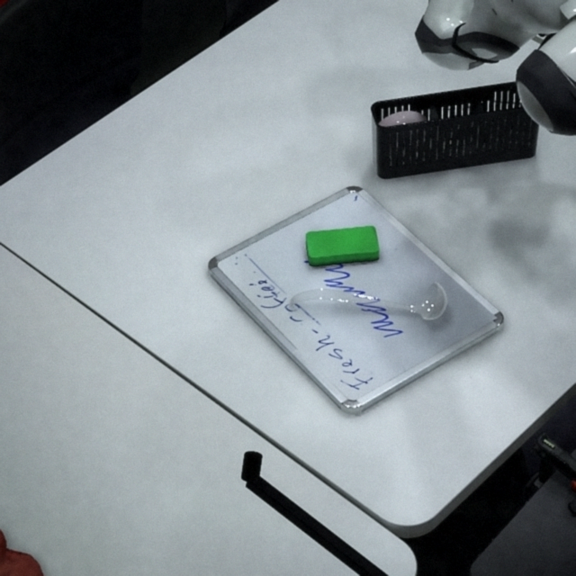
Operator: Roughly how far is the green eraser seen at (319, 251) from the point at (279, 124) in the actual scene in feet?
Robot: 1.1
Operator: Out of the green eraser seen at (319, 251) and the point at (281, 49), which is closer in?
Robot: green eraser seen at (319, 251)
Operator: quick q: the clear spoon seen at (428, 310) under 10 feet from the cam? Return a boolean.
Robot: True
